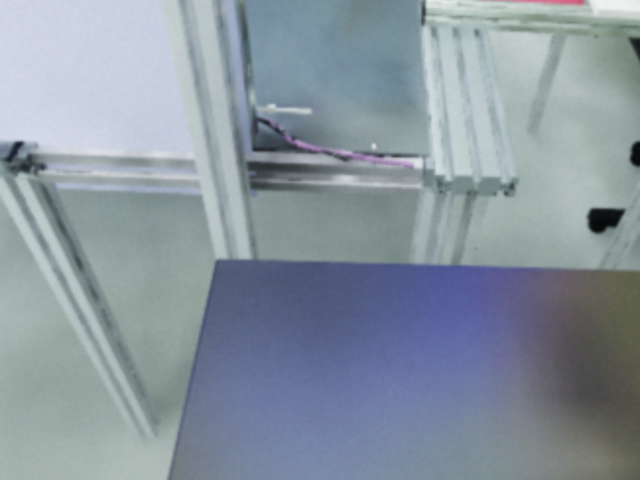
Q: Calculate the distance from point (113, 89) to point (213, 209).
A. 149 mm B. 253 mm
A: A
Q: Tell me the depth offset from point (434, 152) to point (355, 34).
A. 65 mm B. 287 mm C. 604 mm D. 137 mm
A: D
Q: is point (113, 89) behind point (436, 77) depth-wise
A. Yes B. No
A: B
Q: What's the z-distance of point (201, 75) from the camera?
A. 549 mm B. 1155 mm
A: A
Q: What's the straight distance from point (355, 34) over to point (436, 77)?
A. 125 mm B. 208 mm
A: A
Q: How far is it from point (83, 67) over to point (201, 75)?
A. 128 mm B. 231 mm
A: A
